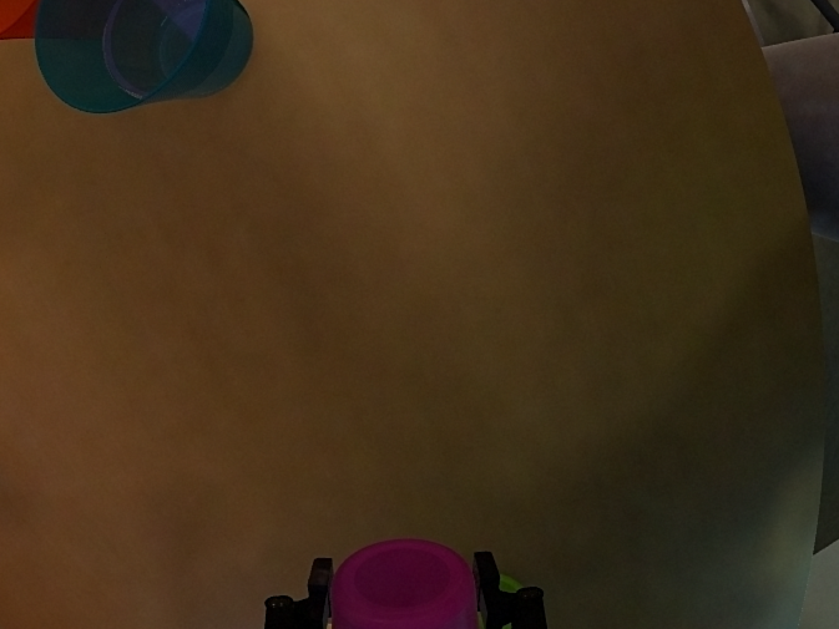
In the wrist camera view, aligning the jaws with the teal blue plastic cup at (x=117, y=31) takes a move of 12 centimetres left and 22 centimetres up.
